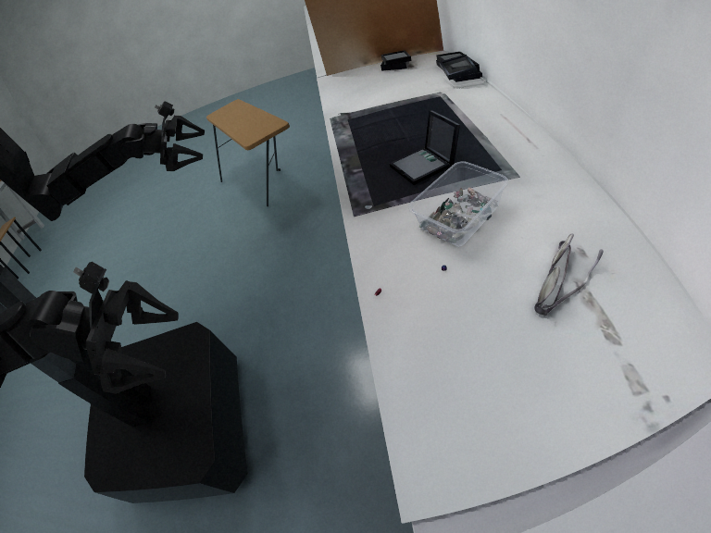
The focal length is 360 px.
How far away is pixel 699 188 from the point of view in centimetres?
33.8

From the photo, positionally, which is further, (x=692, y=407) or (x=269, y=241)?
(x=269, y=241)

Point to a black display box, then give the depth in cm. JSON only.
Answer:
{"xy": [438, 139], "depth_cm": 71.4}

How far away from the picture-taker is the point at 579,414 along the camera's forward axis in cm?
35.8

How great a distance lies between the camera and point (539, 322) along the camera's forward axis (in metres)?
0.452

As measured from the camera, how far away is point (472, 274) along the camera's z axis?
53.0cm

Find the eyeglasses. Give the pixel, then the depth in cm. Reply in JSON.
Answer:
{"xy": [548, 282], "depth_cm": 45.8}

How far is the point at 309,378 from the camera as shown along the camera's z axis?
1295 millimetres

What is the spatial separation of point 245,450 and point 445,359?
101.4cm

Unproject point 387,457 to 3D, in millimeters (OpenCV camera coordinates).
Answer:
(101, 607, 1046)

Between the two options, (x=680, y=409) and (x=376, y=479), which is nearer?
(x=680, y=409)

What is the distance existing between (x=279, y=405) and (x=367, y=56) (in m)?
1.337

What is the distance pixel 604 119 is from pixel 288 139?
2366 millimetres

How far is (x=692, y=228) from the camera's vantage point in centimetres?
37.0

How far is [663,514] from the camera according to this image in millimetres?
242

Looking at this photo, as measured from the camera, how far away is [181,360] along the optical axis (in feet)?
3.827

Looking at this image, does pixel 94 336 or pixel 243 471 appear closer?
pixel 94 336

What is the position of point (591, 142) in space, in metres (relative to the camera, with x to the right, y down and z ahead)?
(0.459, -0.243, 0.579)

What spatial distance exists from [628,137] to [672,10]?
0.794ft
